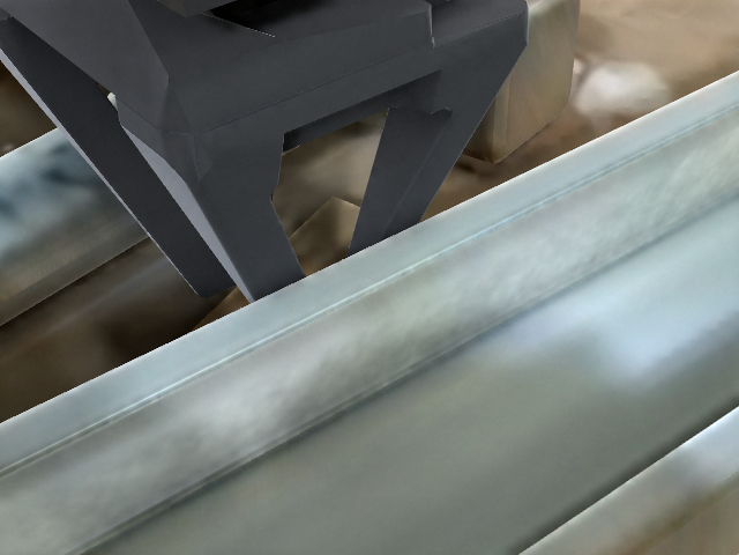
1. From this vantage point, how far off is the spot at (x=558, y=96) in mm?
286 mm
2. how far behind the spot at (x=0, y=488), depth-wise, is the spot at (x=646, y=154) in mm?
47 mm
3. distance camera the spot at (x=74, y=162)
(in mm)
230 mm
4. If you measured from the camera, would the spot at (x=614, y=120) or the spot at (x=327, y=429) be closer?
the spot at (x=327, y=429)
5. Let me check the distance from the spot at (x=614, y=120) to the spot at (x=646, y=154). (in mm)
80 mm
